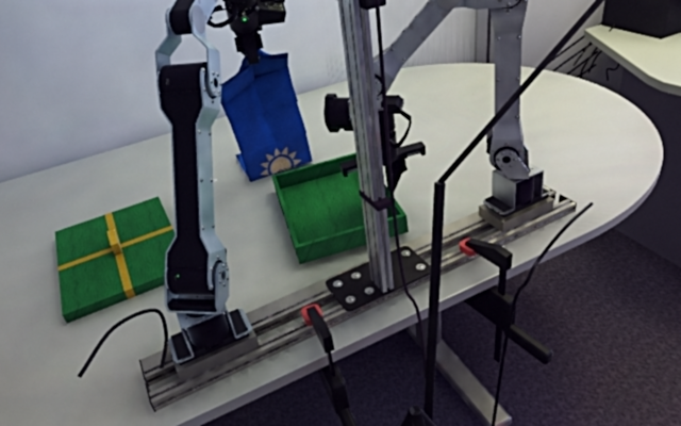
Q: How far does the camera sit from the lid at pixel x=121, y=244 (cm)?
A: 106 cm
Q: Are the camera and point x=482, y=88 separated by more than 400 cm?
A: no
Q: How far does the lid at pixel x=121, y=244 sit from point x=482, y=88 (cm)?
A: 106 cm
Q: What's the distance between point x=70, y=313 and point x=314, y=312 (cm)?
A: 44 cm
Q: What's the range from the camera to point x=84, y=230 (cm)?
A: 112 cm
